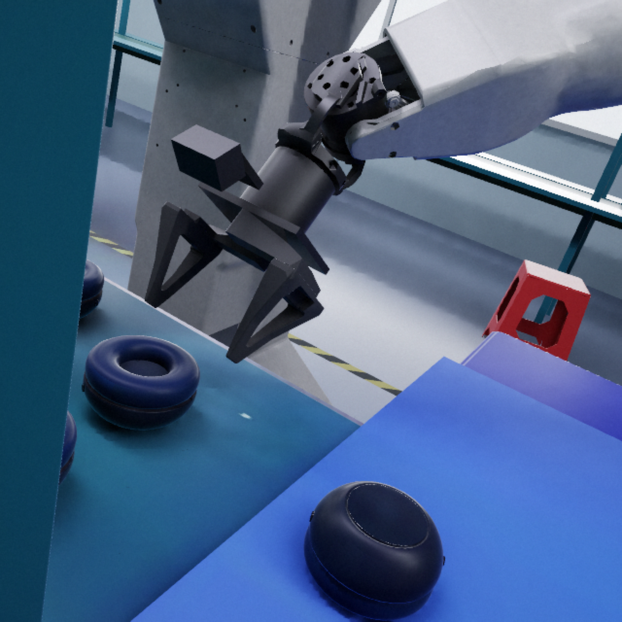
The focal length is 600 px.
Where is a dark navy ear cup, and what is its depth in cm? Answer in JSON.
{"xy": [391, 570], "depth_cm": 32.0}
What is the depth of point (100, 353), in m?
0.42
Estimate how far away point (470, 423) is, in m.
0.57
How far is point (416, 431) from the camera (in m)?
0.53
